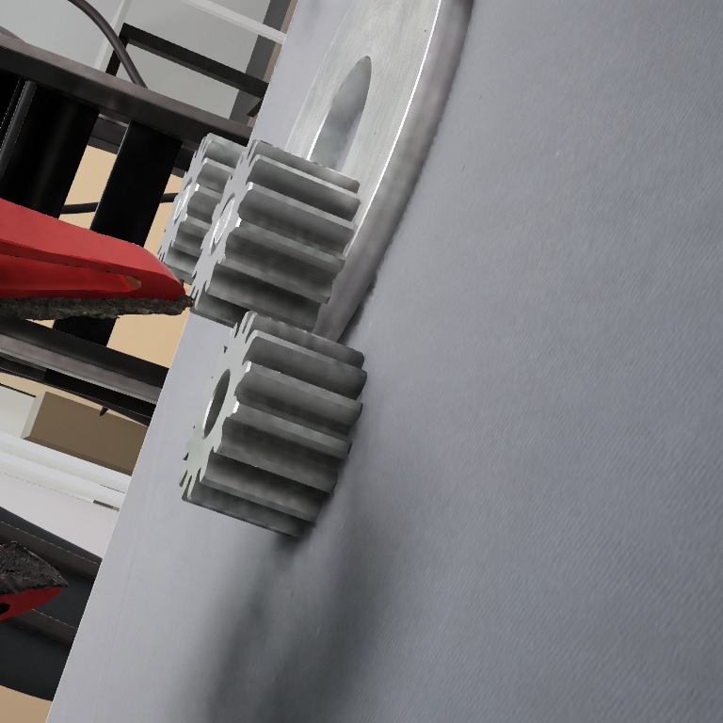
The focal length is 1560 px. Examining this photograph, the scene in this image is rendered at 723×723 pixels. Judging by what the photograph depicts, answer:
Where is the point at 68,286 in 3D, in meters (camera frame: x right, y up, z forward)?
(-0.053, 0.013, 0.280)

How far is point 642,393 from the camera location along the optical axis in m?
0.197

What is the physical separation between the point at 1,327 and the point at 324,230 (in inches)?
21.07

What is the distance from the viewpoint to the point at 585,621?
0.622 ft

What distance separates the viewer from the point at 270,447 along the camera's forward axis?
313 millimetres

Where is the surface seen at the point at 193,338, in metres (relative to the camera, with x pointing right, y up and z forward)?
(-0.060, 0.008, 0.559)

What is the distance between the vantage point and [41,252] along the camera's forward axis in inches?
10.60

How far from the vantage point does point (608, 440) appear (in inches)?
7.93

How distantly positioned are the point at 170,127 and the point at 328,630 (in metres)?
0.627

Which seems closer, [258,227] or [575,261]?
[575,261]

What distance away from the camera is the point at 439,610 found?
0.237 metres

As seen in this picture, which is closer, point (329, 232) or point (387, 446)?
point (387, 446)

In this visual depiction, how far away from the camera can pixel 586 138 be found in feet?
0.819

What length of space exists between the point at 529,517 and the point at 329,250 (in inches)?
5.34

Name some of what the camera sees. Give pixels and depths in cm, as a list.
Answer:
- grey gear [262, 429]: 31.4 cm

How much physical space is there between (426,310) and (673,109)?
0.088 metres

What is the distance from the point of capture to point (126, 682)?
0.448m

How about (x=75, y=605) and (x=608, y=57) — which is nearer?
(x=608, y=57)
